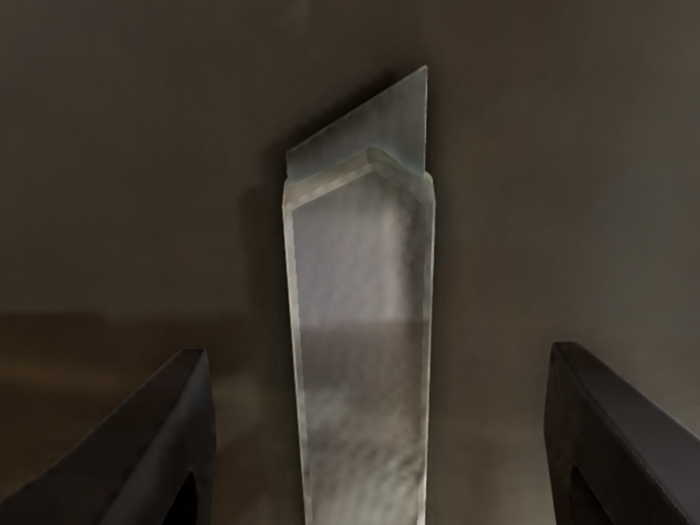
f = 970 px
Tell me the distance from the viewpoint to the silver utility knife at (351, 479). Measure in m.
0.144m
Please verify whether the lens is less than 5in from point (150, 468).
yes
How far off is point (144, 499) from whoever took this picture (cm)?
8.6cm
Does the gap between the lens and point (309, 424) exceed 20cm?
no
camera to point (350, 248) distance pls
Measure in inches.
4.7in
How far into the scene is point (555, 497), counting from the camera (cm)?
11.5cm
